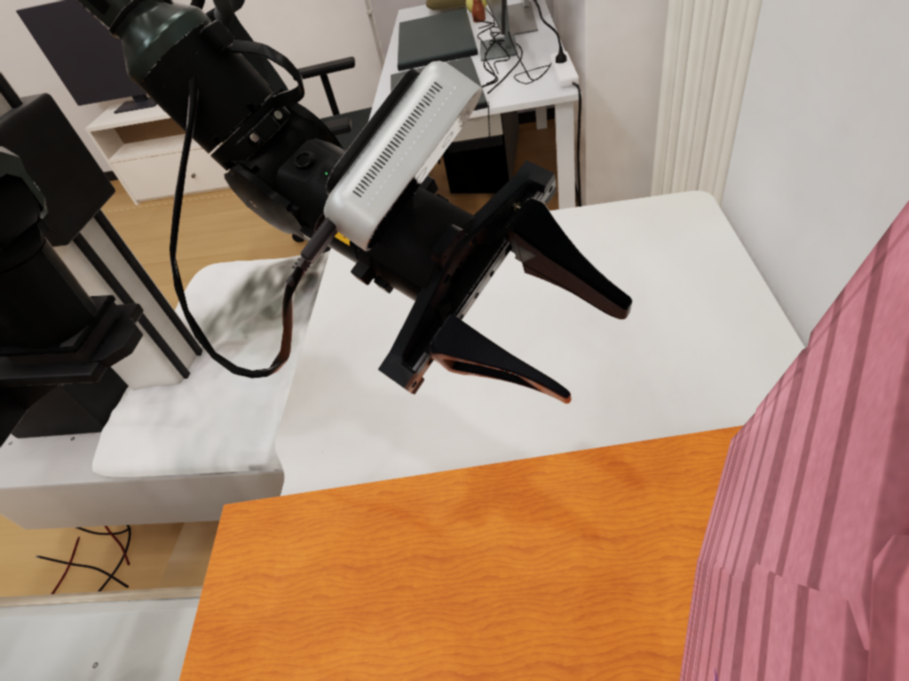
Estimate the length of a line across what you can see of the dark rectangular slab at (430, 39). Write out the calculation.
Real size ≈ 26.8 cm
Opposite edges: (397, 46), (472, 31)
Size in the image = √((472 − 397)² + (46 − 31)²) = 76 px
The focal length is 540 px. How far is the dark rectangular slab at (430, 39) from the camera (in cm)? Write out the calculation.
Distance from the camera = focal length × real size ÷ size in the image = 540 × 26.8 ÷ 76 = 190.4 cm
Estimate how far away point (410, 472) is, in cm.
58.6
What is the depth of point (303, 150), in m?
0.329
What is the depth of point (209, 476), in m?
1.047
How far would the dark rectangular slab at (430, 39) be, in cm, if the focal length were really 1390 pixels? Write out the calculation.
Distance from the camera = focal length × real size ÷ size in the image = 1390 × 26.8 ÷ 76 = 490.2 cm
